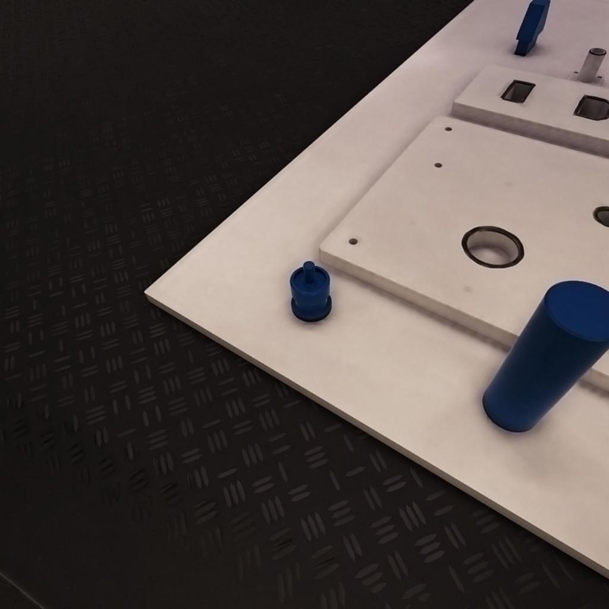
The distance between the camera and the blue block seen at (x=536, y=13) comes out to 25.0 centimetres.
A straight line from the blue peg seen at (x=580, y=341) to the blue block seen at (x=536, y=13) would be 25.5 centimetres long.
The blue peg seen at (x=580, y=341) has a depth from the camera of 8.5 centimetres.
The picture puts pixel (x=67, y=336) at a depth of 16.0 centimetres.
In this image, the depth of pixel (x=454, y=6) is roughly 33.8 centimetres.
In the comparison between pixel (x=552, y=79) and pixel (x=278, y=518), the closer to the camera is pixel (x=278, y=518).
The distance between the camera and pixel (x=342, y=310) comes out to 15.2 centimetres.
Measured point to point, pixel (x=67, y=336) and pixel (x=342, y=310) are 10.3 centimetres apart.
